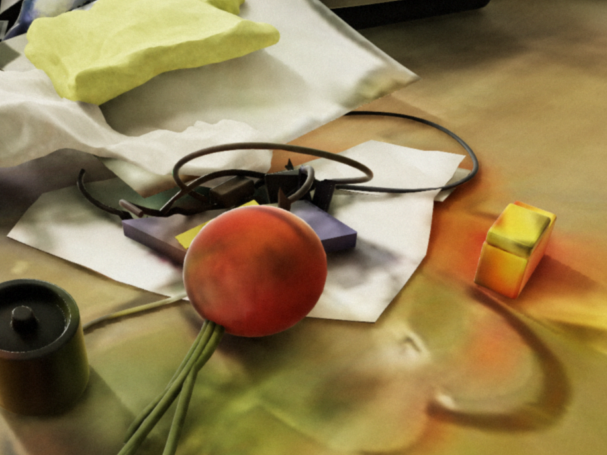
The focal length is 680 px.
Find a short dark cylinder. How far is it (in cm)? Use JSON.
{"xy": [4, 340], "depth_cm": 34.2}
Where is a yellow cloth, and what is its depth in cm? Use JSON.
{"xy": [195, 22], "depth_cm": 56.5}
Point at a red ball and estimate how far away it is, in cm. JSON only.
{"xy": [229, 274], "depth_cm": 36.6}
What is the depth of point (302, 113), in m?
0.556
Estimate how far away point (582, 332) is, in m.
0.422
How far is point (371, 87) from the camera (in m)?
0.590
